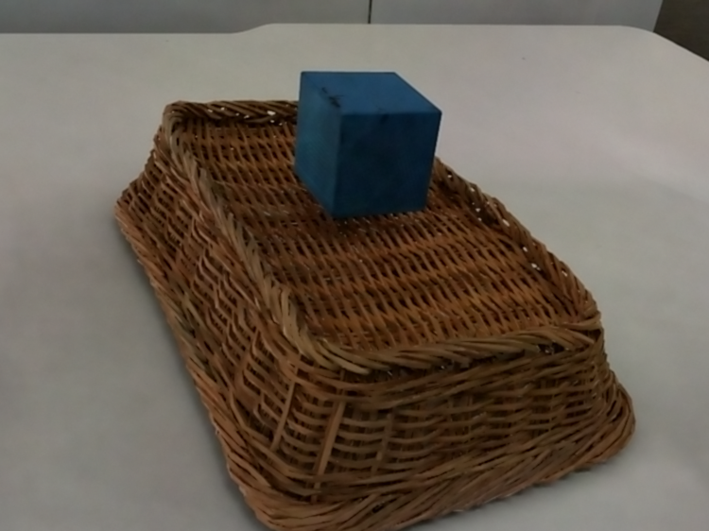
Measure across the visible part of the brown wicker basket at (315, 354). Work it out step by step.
Actual size ≈ 17.4 cm
Edge pixels: (189, 370), (520, 223)
Size in pixels = sqrt((520 - 189)^2 + (370 - 223)^2) = 362 px
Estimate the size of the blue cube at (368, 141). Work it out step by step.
Actual size ≈ 7.0 cm
Edge pixels: (367, 215), (369, 71)
Size in pixels = sqrt((369 - 367)^2 + (215 - 71)^2) = 144 px
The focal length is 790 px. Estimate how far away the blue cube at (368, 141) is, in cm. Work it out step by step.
Depth = focal length * actual size / size in pixels = 790 * 7.0 / 144 = 38.4 cm
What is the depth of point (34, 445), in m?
0.32
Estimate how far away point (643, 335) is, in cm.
45.4
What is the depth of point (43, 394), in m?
0.35
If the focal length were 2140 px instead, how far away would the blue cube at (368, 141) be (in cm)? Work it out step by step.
Depth = focal length * actual size / size in pixels = 2140 * 7.0 / 144 = 104.0 cm
